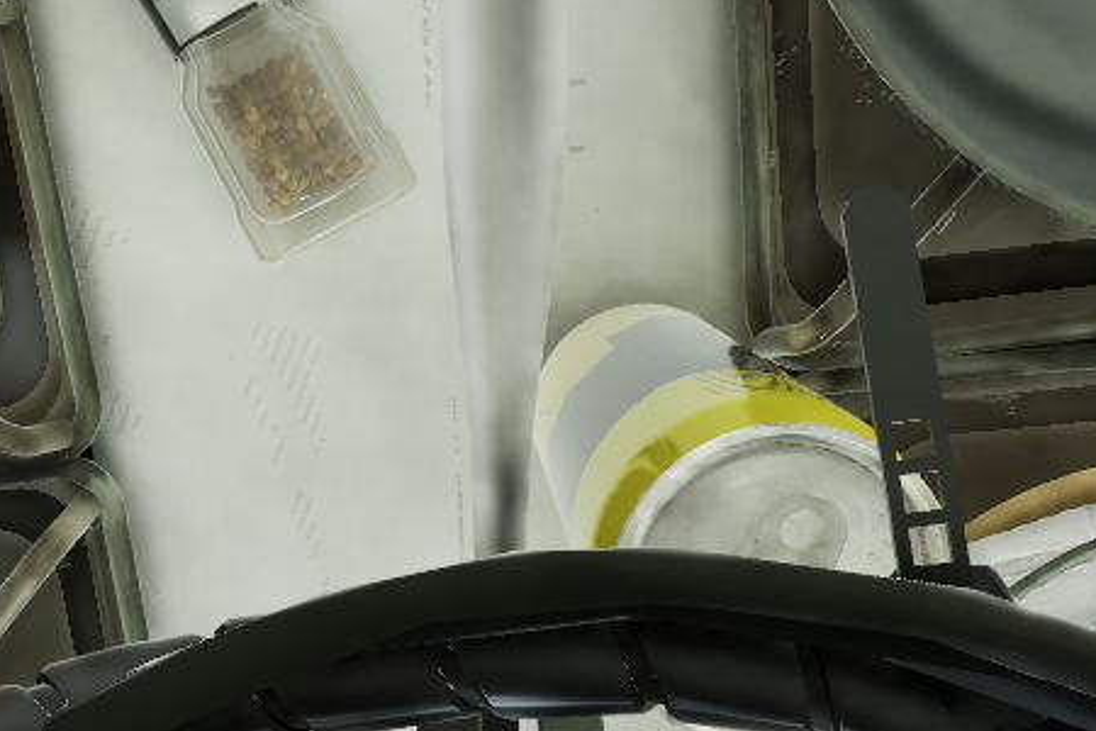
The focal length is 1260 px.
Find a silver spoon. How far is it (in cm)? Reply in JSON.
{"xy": [490, 166], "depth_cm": 12.9}
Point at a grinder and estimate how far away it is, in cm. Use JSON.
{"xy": [310, 108], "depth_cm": 27.6}
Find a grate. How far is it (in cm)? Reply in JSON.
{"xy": [809, 342], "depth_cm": 29.8}
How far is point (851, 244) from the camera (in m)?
0.12
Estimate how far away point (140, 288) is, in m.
0.33
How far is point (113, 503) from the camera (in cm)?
33.1
